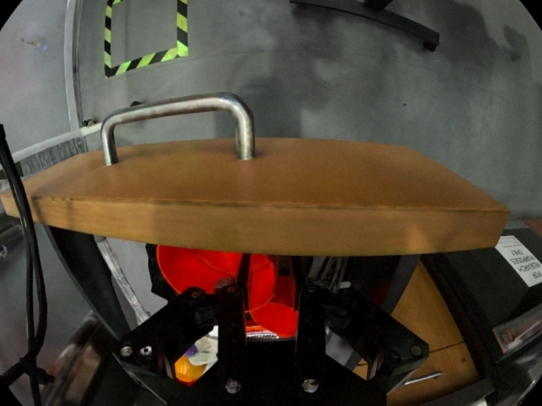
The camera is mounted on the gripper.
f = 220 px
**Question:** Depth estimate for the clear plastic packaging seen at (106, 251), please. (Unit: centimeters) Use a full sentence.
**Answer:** The camera sees the clear plastic packaging seen at (106, 251) at a depth of 15.6 centimeters.

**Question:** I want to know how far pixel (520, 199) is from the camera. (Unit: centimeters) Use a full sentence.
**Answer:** Pixel (520, 199) lies at roughly 77.9 centimeters from the camera.

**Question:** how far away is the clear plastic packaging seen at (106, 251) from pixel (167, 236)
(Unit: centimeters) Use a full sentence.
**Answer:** The distance of pixel (167, 236) from the clear plastic packaging seen at (106, 251) is about 13.9 centimeters.

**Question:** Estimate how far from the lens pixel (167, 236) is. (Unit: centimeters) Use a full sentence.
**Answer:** In camera coordinates, pixel (167, 236) has a depth of 7.4 centimeters.

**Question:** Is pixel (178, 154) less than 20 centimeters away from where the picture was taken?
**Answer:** yes

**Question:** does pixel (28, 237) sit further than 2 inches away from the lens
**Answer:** yes

